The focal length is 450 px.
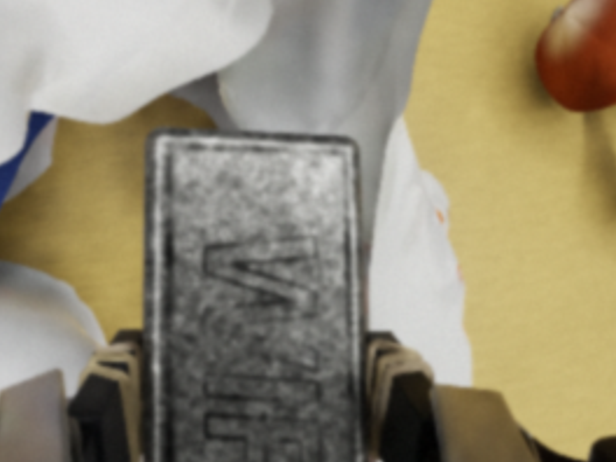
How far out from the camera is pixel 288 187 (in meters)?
0.101

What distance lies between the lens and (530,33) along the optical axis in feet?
1.240

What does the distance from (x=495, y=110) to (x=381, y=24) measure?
205 millimetres

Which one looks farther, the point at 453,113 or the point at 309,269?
the point at 453,113

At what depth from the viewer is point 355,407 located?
9.8 cm

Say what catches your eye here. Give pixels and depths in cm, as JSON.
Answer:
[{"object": "dark grey block", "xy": [274, 243], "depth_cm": 9.8}, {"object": "red plush vegetable", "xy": [600, 33], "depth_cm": 30.9}]

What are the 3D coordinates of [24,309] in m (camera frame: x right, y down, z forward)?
(-0.144, 0.040, 0.202)

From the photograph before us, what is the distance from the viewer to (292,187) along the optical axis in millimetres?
101

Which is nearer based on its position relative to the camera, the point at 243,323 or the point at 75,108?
the point at 243,323

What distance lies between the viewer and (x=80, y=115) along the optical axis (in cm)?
12.4

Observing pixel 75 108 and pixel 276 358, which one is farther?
pixel 75 108

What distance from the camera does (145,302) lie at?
89 mm

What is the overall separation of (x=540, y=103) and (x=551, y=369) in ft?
0.658

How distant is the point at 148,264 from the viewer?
0.090m

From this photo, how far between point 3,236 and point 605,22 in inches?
14.66

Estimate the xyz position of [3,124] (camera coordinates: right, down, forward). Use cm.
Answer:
(-10.0, -3.4, 13.5)

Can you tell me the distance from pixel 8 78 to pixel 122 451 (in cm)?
11.9

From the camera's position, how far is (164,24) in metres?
0.135
